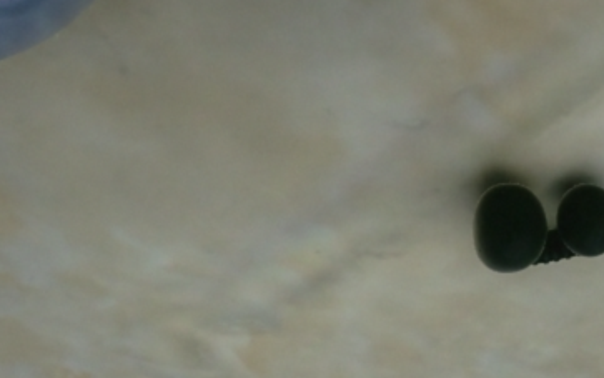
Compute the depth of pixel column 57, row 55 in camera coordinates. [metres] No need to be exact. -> 0.16
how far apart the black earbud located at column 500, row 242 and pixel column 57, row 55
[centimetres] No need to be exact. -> 8
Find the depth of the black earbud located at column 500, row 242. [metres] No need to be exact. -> 0.16
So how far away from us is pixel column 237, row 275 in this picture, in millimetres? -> 207
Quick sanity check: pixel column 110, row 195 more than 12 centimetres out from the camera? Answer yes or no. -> yes
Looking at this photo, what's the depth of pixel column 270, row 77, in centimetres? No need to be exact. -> 16
